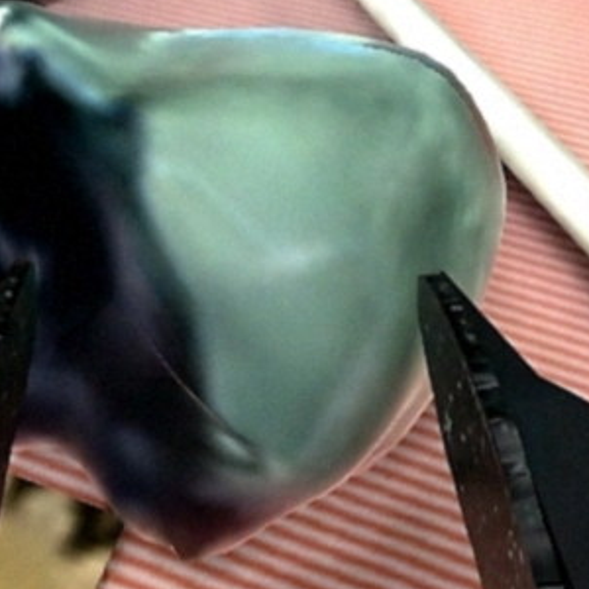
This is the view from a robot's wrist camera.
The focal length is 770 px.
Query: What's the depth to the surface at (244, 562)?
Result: About 235 millimeters.
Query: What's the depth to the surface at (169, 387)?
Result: About 196 millimeters.
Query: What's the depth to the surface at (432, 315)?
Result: About 119 millimeters.
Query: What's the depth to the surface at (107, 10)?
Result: About 366 millimeters.
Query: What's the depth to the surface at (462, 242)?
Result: About 196 millimeters.
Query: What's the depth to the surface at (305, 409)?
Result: About 178 millimeters.
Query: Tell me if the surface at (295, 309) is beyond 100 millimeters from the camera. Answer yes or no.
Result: Yes.
